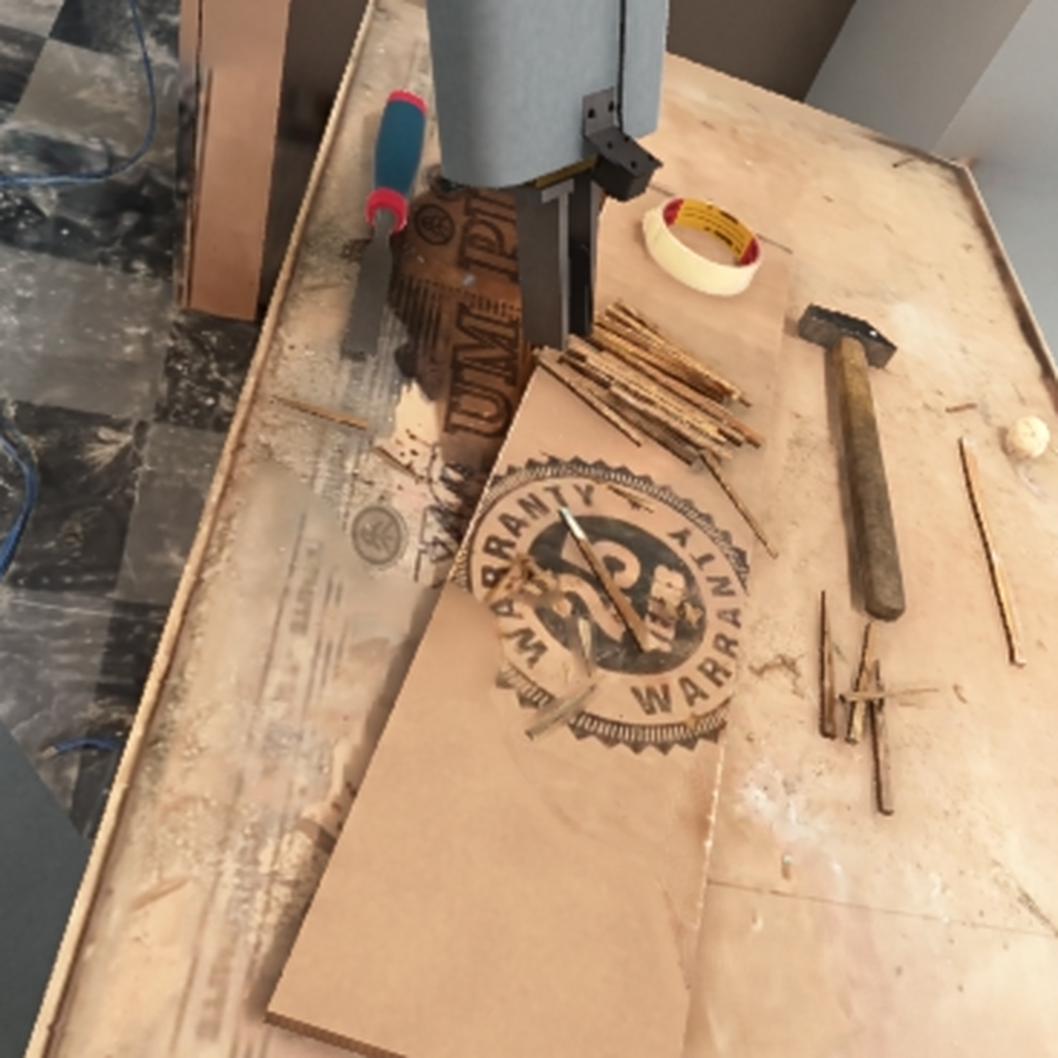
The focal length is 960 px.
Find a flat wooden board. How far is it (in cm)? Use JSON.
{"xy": [445, 929], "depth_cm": 38.0}
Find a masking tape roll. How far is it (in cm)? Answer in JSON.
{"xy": [748, 258], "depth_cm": 74.7}
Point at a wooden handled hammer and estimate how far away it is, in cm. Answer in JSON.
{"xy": [837, 338], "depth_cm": 75.0}
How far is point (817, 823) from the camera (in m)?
0.494
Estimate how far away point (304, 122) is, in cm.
124.2
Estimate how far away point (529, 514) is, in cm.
52.4
